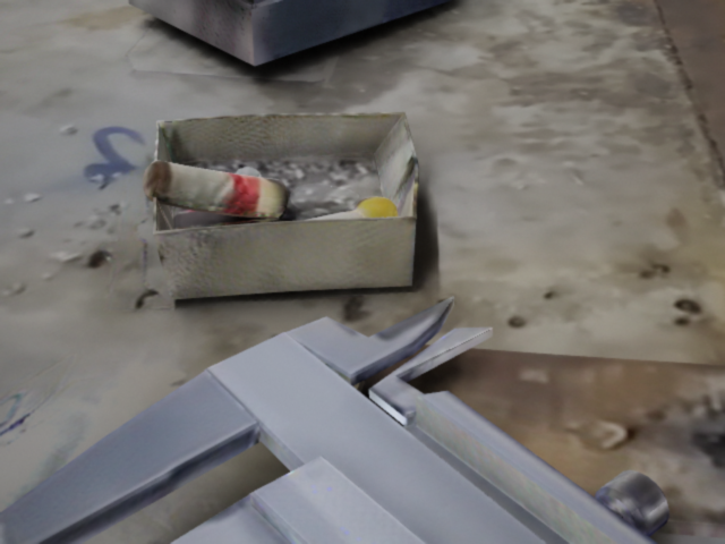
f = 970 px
Question: Depth of the steel vernier caliper @ column 159, row 448 from the viewer? Use mm. Use a full sentence.
Answer: The camera depth at the steel vernier caliper @ column 159, row 448 is 118 mm.

Question: Let me know whether point column 414, row 366 is farther from the camera than 330 mm.
Answer: Nope

Question: Find the depth of point column 131, row 479. Use mm. Use a full sentence.
Answer: Point column 131, row 479 sits 113 mm from the camera.

Question: Distance between the cigarette butt @ column 266, row 198 and point column 175, row 292 please
Use mm. Use a full sentence.
Answer: Measured in 3D, the distance from the cigarette butt @ column 266, row 198 to point column 175, row 292 is 29 mm.

Question: I'd like to know which is nearer the camera: point column 202, row 24 or the cigarette butt @ column 266, row 198. Use a full sentence.
Answer: Depth-wise, of point column 202, row 24 and the cigarette butt @ column 266, row 198, the nearer is the cigarette butt @ column 266, row 198.

Question: Looking at this photo, what's the depth of point column 175, row 292? Use mm. Use a full sentence.
Answer: In camera coordinates, point column 175, row 292 has a depth of 177 mm.

